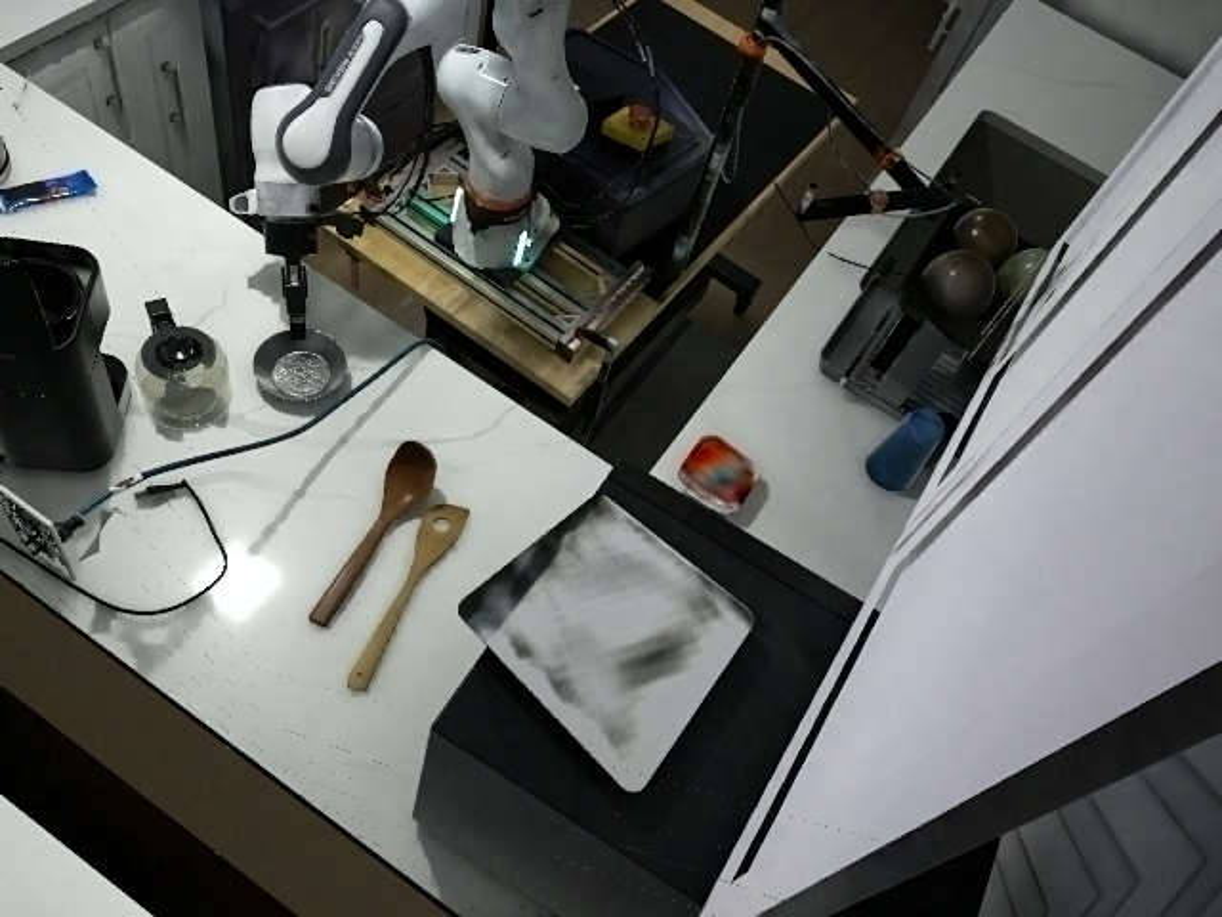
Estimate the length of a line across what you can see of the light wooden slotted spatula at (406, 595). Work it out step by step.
Real span ~ 29.4 cm
Opposite edges: (359, 691), (452, 504)
Apparent span = sqrt((452 - 359)**2 + (691 - 504)**2) = 209 px
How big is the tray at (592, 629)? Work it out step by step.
Real span ~ 22.8 cm
Opposite edges: (532, 544), (696, 709)
Apparent span = sqrt((696 - 532)**2 + (709 - 544)**2) = 233 px
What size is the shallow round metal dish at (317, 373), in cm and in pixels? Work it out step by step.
Real span ~ 13.3 cm
Opposite edges: (252, 364), (347, 364)
Apparent span = 347 - 252 = 95 px
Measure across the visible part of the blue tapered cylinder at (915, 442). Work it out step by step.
Real span ~ 14.9 cm
Opposite edges: (875, 483), (941, 417)
Apparent span = sqrt((941 - 875)**2 + (483 - 417)**2) = 93 px
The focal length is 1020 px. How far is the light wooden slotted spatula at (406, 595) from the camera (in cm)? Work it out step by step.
Depth = focal length * real span / apparent span = 1020 * 29.4 / 209 = 143.5 cm
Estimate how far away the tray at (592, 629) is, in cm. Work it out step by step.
Depth = focal length * real span / apparent span = 1020 * 22.8 / 233 = 99.8 cm
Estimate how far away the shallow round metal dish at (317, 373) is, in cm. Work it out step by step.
Depth = focal length * real span / apparent span = 1020 * 13.3 / 95 = 142.8 cm
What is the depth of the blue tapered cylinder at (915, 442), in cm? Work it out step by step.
Depth = focal length * real span / apparent span = 1020 * 14.9 / 93 = 163.4 cm
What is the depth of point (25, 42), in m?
1.783
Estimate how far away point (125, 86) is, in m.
2.073
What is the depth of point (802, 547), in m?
1.538
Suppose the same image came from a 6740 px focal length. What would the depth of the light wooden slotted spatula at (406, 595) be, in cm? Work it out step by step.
Depth = focal length * real span / apparent span = 6740 * 29.4 / 209 = 948.1 cm
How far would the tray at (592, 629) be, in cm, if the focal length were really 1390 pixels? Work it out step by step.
Depth = focal length * real span / apparent span = 1390 * 22.8 / 233 = 136.0 cm
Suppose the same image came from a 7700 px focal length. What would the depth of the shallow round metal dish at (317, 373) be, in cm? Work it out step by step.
Depth = focal length * real span / apparent span = 7700 * 13.3 / 95 = 1078.0 cm
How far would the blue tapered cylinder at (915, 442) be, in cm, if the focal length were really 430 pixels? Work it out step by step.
Depth = focal length * real span / apparent span = 430 * 14.9 / 93 = 68.9 cm
